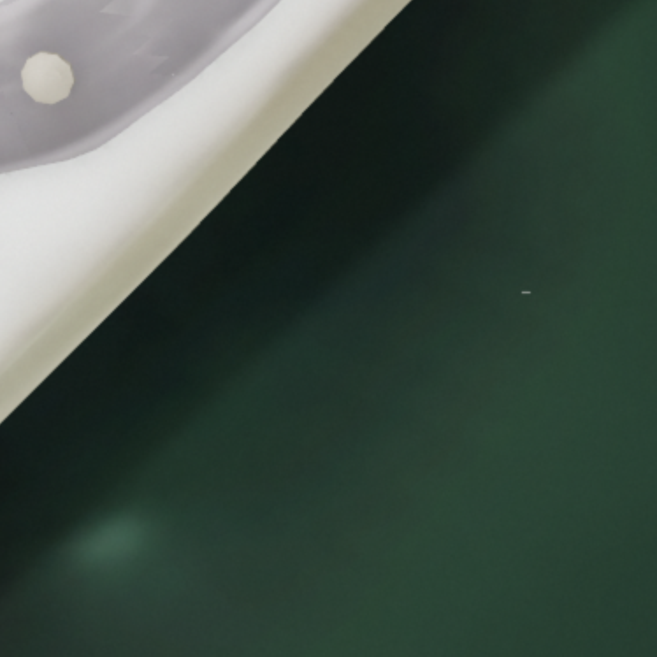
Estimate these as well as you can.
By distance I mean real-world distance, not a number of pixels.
how far away is pixel [113, 104] from pixel [160, 53]
Answer in a sentence. Answer: As the crow flies, pixel [160, 53] to pixel [113, 104] is 1.4 cm.
What is the depth value of pixel [116, 95]? Answer in a sentence. Answer: Looking through the camera, pixel [116, 95] is about 25.3 cm away.
Camera distance of pixel [160, 53]? Answer in a sentence. Answer: The distance between the lens and pixel [160, 53] is 24.9 cm.
If I drew a straight line from pixel [92, 71] to pixel [116, 95], how long would it be? Answer in a sentence. Answer: The actual distance between pixel [92, 71] and pixel [116, 95] is close to 0.6 cm.
